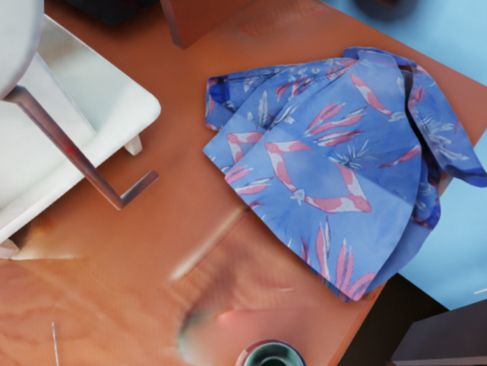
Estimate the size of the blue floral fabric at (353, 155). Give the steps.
Real size: about 22.1 cm
Edge pixels: (267, 66), (429, 234)
Size in pixels = sqrt((429 - 267)^2 + (234 - 66)^2) = 233 px
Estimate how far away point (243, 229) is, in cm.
26.6
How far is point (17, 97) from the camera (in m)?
0.13
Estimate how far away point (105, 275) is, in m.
0.25
